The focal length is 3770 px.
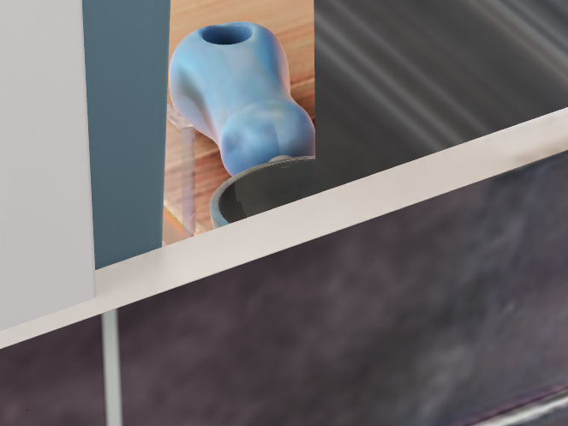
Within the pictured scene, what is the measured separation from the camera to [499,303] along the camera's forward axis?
55.4 cm

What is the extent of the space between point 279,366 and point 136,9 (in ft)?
0.217

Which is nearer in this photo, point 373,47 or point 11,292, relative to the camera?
point 11,292

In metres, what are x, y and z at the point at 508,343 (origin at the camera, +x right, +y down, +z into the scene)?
(0.033, 0.019, 0.559)

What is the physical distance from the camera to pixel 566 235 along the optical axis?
1.817 feet

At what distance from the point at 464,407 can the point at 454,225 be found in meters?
0.034

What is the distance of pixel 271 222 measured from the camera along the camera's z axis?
523 mm

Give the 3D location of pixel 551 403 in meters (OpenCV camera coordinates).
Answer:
(0.040, 0.029, 0.570)

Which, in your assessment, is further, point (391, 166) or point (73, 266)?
point (391, 166)

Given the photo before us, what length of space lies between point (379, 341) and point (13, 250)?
0.070 m

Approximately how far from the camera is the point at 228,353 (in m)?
0.530

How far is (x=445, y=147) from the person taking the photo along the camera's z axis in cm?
59.5

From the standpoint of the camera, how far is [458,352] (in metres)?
0.554

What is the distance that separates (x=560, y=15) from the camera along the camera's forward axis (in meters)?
0.551

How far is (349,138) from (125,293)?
122 millimetres

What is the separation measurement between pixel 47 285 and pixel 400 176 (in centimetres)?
5.8

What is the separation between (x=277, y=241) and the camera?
1.705 feet

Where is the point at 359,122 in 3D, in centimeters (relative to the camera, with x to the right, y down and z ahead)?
(1.2, -1.5, 62.0)

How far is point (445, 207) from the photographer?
53.8 centimetres
